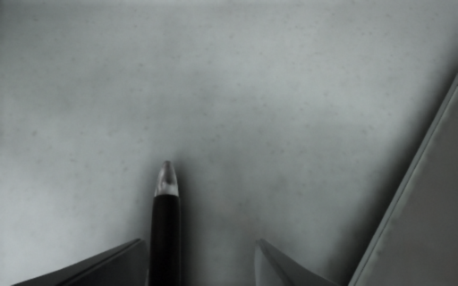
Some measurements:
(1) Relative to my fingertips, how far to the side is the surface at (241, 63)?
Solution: right 0.6 inches
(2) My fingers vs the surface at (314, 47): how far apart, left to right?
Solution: right 2.2 inches
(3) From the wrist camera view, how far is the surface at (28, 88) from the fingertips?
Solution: 4.9 inches
